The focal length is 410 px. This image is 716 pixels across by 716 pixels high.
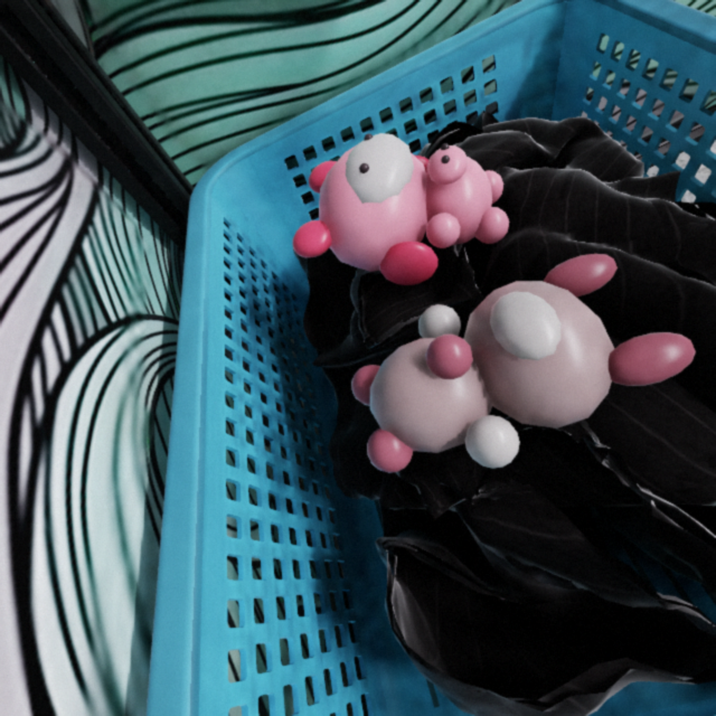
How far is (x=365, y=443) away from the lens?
0.150 m

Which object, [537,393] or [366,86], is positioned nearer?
[537,393]

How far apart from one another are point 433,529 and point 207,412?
4.22 inches

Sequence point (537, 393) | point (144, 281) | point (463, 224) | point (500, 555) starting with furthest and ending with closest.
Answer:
point (144, 281)
point (463, 224)
point (500, 555)
point (537, 393)

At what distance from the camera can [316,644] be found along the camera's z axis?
0.150 meters

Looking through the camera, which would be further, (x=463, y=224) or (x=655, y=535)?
(x=463, y=224)

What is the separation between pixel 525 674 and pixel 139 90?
1.096ft

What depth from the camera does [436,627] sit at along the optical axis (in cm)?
15.2

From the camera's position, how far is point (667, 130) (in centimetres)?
19.1

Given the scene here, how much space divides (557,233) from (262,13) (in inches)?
8.21

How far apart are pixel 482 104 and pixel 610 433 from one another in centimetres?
23.3

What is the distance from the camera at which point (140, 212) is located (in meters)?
0.269

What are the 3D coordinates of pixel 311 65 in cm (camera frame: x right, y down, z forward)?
(-2.9, -18.0, 25.0)

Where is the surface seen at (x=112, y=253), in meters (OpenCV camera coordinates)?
(-0.135, -0.057, 0.222)

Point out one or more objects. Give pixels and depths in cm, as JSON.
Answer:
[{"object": "small pink figurine", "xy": [387, 209], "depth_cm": 13.8}]

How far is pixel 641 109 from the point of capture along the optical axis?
0.664 ft

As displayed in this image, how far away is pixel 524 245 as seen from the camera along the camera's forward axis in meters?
0.147

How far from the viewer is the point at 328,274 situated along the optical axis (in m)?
0.215
